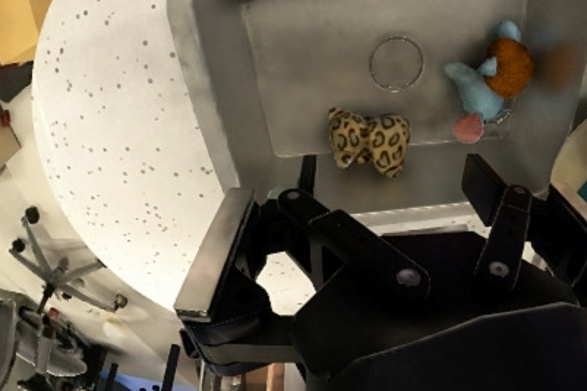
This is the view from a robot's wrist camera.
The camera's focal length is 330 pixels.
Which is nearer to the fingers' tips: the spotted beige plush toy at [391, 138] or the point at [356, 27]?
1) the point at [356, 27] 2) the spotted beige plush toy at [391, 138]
2) the spotted beige plush toy at [391, 138]
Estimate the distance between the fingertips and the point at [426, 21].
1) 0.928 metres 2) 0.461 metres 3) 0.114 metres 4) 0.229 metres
3) 0.114 metres
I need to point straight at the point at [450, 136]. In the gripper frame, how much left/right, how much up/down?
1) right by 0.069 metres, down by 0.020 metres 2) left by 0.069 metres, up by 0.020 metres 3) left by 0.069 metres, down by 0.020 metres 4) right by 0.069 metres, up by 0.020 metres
1) right by 0.069 metres, down by 0.020 metres
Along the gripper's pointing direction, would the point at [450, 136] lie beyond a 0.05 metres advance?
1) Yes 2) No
1) Yes
